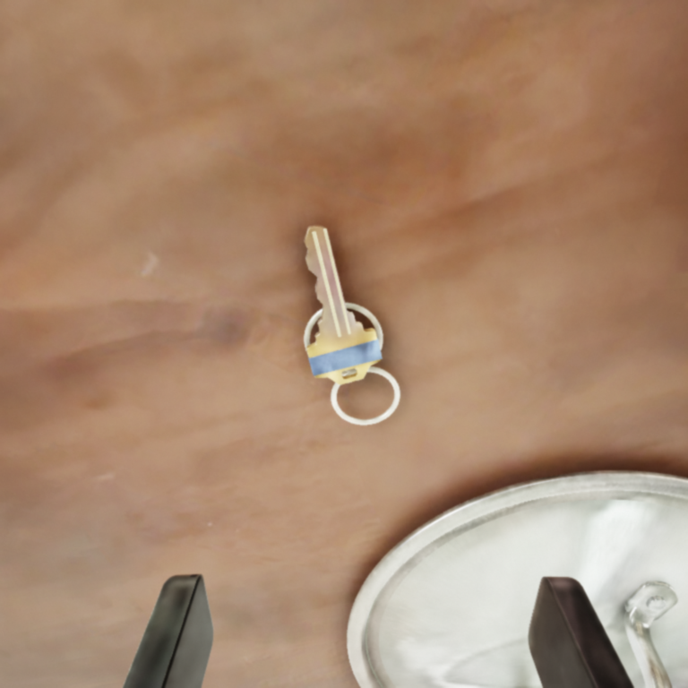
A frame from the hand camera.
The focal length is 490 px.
the surface at 59,440 camera depth - 18 cm
the small metal key seen at 338,351 range from camera - 15 cm
z offset the surface at 361,506 from the surface at 169,587 - 10 cm
